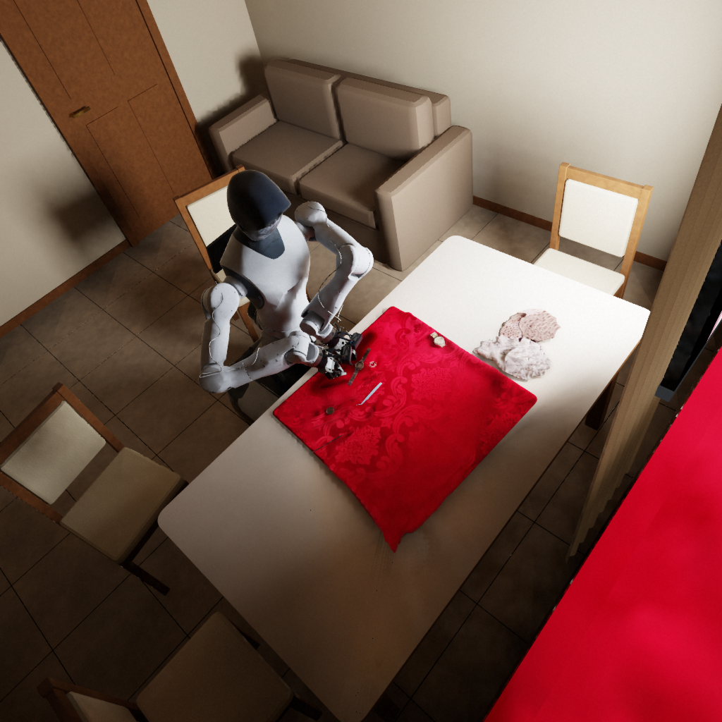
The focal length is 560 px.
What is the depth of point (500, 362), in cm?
218.2
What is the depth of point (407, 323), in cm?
240.8
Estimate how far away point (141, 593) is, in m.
2.66
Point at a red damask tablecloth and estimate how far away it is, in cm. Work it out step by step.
Position in the image: (453, 388)
Edge pixels: (337, 477), (465, 350)
Size in the image = sqrt((465 - 337)**2 + (477 - 350)**2) = 180 px
Physical size ~ 72.8 cm
Depth = focal length * physical size / size in the image = 560 * 72.8 / 180 = 226.5 cm
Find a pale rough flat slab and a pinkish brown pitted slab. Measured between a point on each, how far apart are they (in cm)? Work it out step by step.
Pale rough flat slab: pixel (515, 354), depth ~ 218.0 cm
Pinkish brown pitted slab: pixel (528, 323), depth ~ 226.5 cm
Gap across the image ~ 14.8 cm
Depth gap = 226.5 - 218.0 = 8.5 cm
Distance = sqrt(gap across the image**2 + depth gap**2) = sqrt(14.8**2 + 8.5**2) = 17.1 cm
